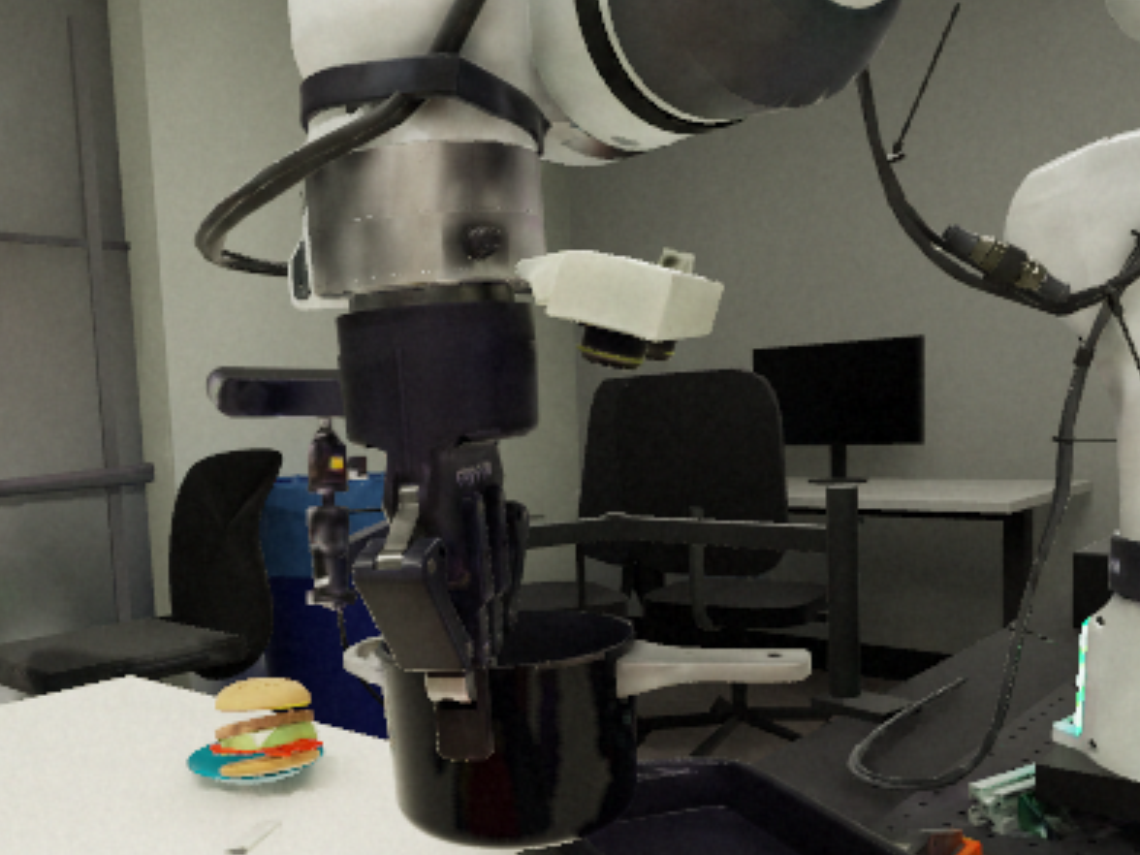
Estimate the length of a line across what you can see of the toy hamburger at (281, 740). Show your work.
Physical size ~ 6.8 cm
Edge pixels: (221, 753), (319, 733)
Apparent size = sqrt((319 - 221)**2 + (753 - 733)**2) = 100 px
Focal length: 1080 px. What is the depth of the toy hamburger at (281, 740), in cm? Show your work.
Distance = focal length * physical size / apparent size = 1080 * 6.8 / 100 = 73.4 cm
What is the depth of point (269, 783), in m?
0.75
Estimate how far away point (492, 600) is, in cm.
42.5
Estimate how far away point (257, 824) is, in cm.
66.7
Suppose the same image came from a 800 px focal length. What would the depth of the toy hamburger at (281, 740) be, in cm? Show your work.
Distance = focal length * physical size / apparent size = 800 * 6.8 / 100 = 54.4 cm
